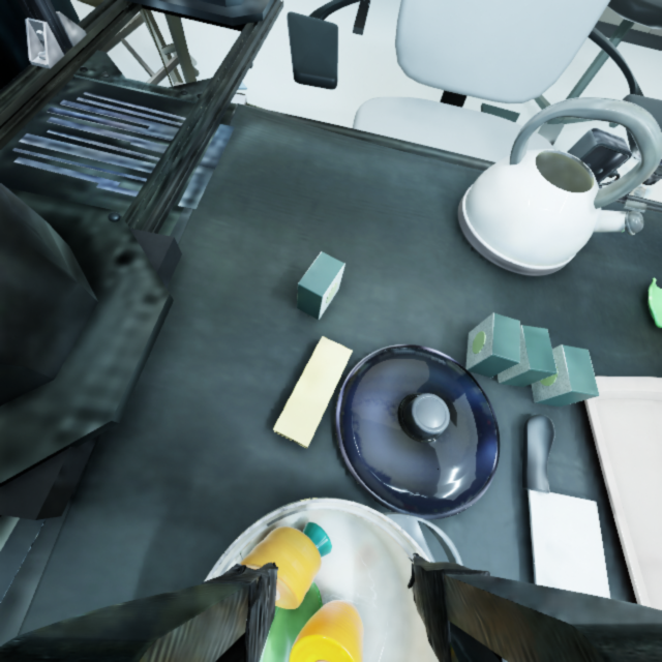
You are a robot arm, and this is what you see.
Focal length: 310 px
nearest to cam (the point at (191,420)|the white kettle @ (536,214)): The point at (191,420).
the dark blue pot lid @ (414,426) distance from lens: 21cm.
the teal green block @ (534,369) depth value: 22cm.
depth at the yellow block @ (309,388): 22cm.
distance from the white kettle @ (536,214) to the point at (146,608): 33cm.
